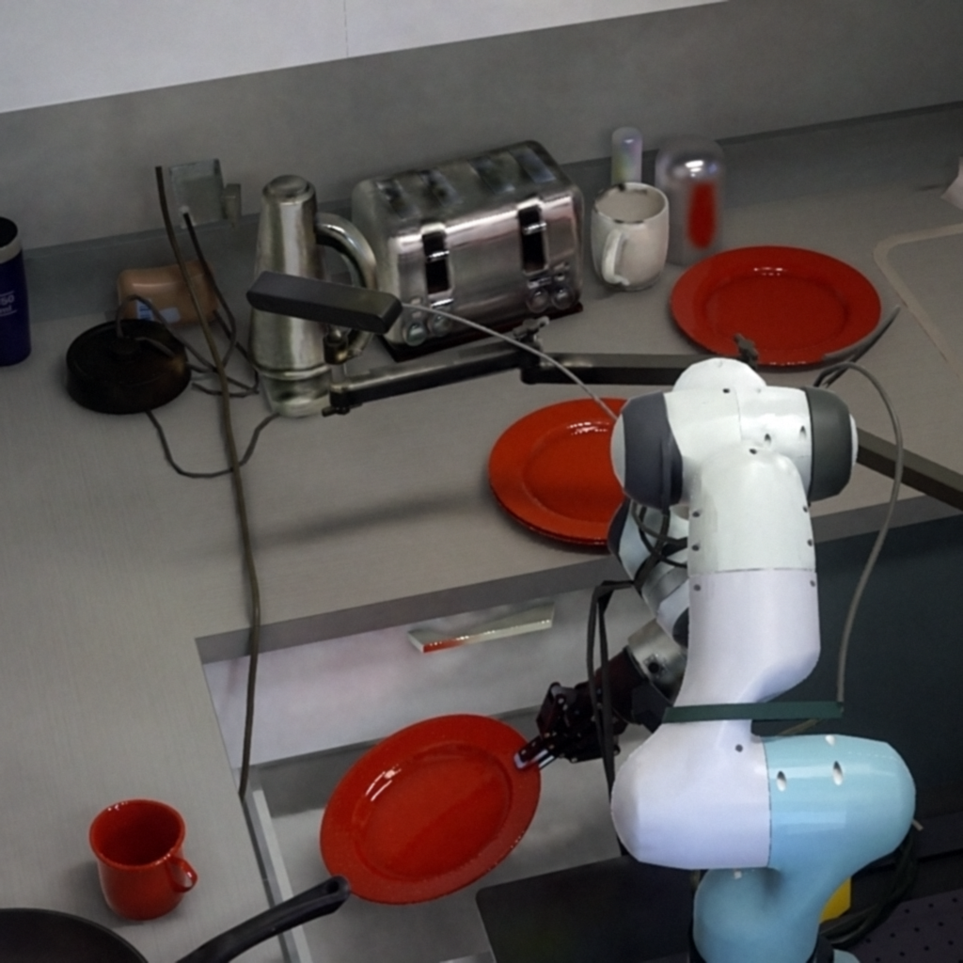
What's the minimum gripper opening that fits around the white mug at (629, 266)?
about 0.10 m
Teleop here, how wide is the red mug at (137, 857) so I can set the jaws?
about 0.08 m
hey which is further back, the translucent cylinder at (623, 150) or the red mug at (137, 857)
the translucent cylinder
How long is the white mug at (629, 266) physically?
about 0.14 m
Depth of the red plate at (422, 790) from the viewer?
about 2.78 m
